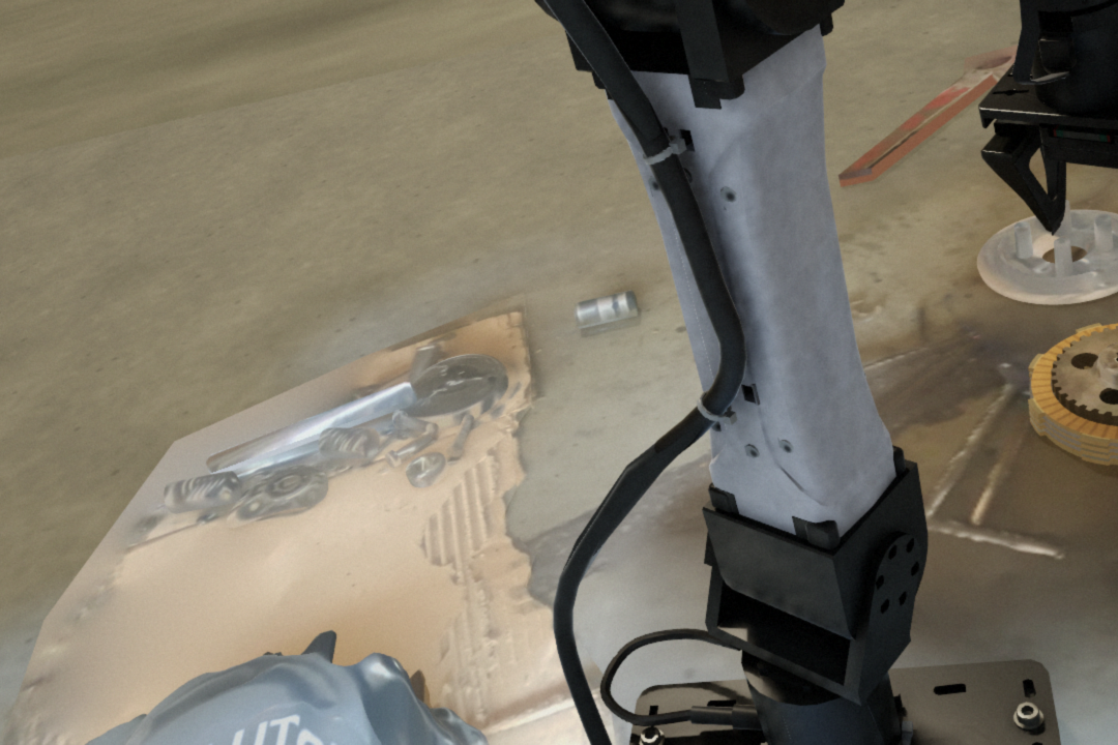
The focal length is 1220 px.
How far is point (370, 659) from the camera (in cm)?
58.0
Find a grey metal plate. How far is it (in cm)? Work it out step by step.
Position in the image: (300, 477)
Edge pixels: (234, 505), (327, 478)
Size in pixels = √((327 - 234)² + (505 - 478)²) = 97 px
Physical size ≈ 7.3 cm
Depth = focal length · physical size / size in pixels = 1220 · 7.3 / 97 = 91.8 cm
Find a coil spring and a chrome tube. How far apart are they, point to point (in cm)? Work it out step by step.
Coil spring: pixel (228, 490), depth ≈ 89.5 cm
Chrome tube: pixel (286, 437), depth ≈ 92.8 cm
Offset in the image plane ≈ 5.0 cm
Depth offset = 92.8 - 89.5 = 3.3 cm
Straight-line distance = √(offset in the image plane² + depth offset²) = √(5.0² + 3.3²) = 6.0 cm
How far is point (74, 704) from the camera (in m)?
0.771
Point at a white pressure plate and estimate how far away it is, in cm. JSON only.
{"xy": [1028, 281], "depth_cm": 85.4}
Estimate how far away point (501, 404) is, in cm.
91.8
